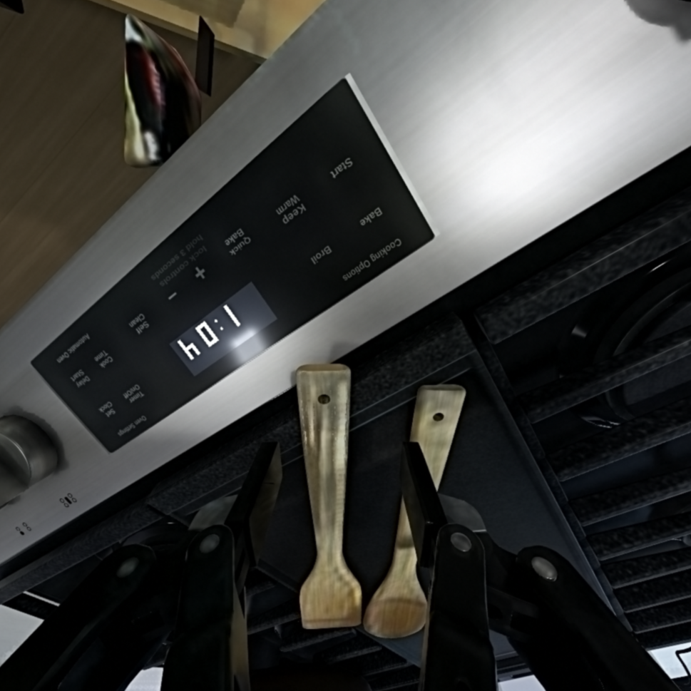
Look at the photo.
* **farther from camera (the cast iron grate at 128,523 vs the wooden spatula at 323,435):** The cast iron grate.
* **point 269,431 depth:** 15.8 cm.
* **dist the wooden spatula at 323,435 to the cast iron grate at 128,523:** 16.6 cm.
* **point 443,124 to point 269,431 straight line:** 17.5 cm.
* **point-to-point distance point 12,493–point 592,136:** 38.2 cm.
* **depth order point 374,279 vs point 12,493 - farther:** Point 12,493.
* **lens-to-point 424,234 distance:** 13.0 cm.
